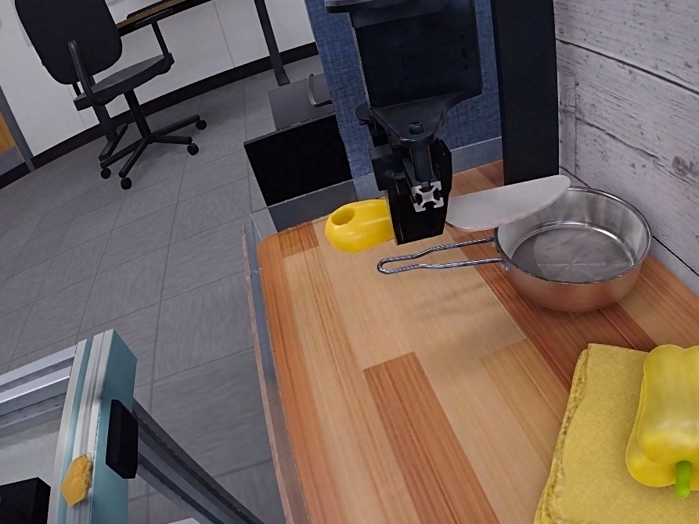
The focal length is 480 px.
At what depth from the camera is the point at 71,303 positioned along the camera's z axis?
1431 mm

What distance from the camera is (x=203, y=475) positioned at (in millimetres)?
486

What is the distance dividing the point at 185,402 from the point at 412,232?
3.010 feet

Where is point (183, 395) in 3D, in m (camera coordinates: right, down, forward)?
(-0.374, 0.293, 0.996)

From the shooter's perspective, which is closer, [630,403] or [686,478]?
[686,478]

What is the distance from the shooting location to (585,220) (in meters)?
0.30

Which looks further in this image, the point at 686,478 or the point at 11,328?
the point at 11,328

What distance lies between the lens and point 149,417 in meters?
0.42

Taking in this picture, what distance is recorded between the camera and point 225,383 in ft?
3.26

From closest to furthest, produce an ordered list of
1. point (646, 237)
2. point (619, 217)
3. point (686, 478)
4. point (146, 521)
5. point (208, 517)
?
point (686, 478) < point (646, 237) < point (619, 217) < point (208, 517) < point (146, 521)

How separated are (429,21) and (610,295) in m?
0.18

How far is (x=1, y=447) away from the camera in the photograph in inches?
13.46

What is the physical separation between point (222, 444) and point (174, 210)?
1107 mm

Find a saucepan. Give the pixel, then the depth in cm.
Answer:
(568,260), 28.3 cm

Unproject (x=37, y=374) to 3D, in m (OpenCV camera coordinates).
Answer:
(-0.281, 0.097, 0.357)

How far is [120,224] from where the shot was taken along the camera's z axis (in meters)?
1.79

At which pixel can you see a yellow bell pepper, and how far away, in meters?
[686, 451], 0.131 meters

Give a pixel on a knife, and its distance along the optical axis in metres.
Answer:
(505, 207), 0.219 metres

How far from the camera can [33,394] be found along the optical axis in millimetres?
332

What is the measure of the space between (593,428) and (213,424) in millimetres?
863
